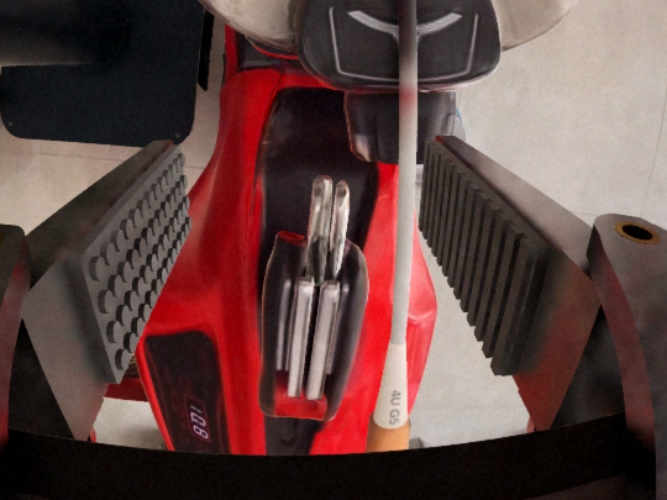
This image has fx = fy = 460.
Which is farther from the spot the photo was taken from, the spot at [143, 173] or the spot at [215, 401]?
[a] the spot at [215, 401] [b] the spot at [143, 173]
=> [a] the spot at [215, 401]
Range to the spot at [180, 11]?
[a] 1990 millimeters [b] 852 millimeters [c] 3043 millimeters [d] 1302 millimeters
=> [b] 852 millimeters
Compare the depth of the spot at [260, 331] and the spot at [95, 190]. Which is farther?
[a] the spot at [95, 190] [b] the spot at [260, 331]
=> [b] the spot at [260, 331]
